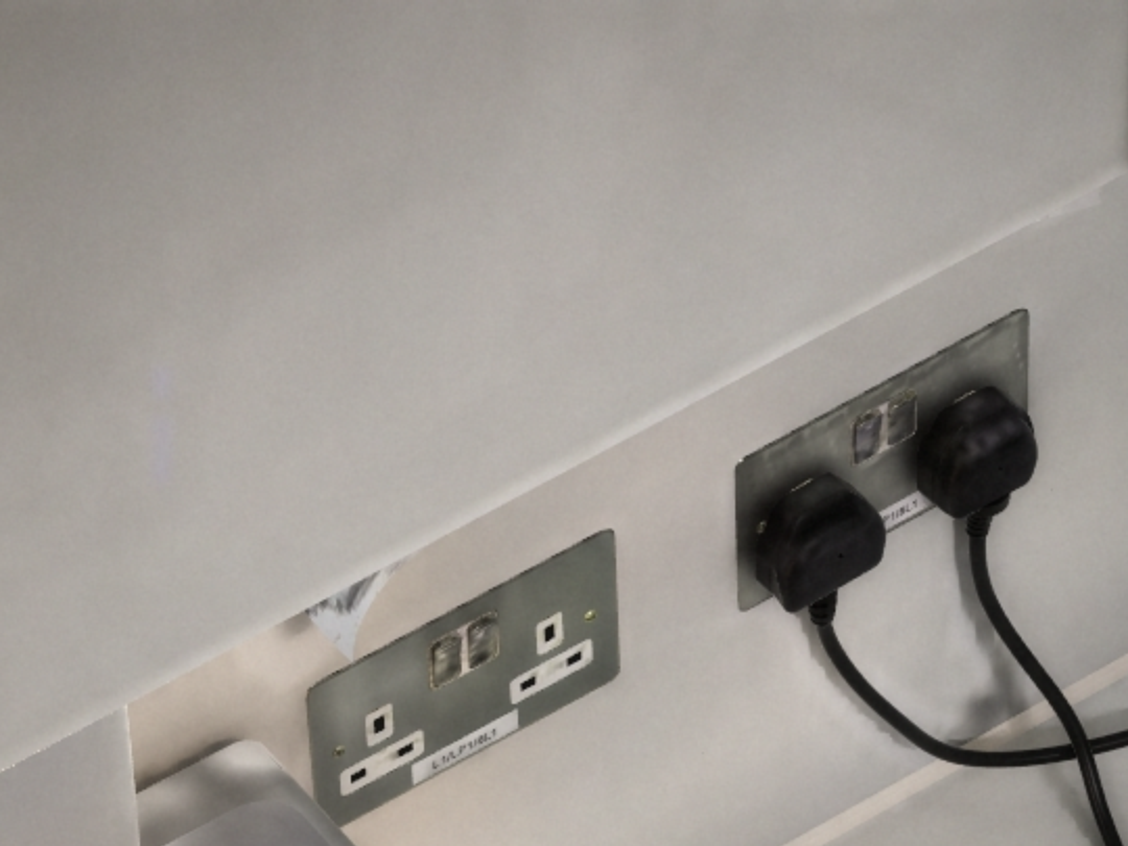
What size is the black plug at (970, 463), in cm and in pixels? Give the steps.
Physical size ~ 5.2 cm
Endpoints: (938, 505), (1019, 403)
Size in the image = sqrt((1019 - 938)**2 + (505 - 403)**2) = 130 px
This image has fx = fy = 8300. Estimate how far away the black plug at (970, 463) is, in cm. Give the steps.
Distance = focal length * physical size / size in the image = 8300 * 5.2 / 130 = 332.0 cm
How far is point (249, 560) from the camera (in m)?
2.648
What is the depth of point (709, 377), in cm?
273.4
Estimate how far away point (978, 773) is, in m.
3.479
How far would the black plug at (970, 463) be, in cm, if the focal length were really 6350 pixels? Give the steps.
Distance = focal length * physical size / size in the image = 6350 * 5.2 / 130 = 254.0 cm
